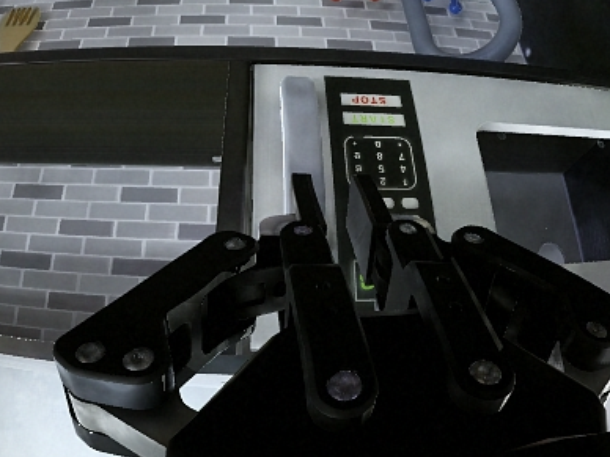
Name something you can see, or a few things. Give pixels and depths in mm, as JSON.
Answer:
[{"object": "faucet", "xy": [511, 21], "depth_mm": 304}, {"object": "wooden utensil", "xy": [21, 25], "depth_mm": 377}]

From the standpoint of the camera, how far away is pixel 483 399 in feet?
0.245

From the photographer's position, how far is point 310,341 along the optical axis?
0.084 metres

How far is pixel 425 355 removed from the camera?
0.297 ft

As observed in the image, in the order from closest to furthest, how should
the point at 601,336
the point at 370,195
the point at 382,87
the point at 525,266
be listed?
the point at 601,336 < the point at 525,266 < the point at 370,195 < the point at 382,87

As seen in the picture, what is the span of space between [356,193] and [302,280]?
2.64 inches

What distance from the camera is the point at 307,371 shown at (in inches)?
3.11

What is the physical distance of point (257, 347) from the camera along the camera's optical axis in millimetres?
196

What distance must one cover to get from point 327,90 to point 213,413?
201 millimetres

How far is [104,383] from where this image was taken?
0.256ft

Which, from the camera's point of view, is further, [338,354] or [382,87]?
[382,87]

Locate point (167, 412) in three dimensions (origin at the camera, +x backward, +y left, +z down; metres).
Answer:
(-0.082, 0.024, 0.034)

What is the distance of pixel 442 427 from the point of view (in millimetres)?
75

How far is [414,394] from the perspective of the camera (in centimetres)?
8.2

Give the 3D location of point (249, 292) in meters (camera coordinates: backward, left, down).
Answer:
(-0.125, 0.014, 0.017)

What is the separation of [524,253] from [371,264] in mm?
45

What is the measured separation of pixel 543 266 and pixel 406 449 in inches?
2.61

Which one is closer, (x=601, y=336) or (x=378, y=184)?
(x=601, y=336)
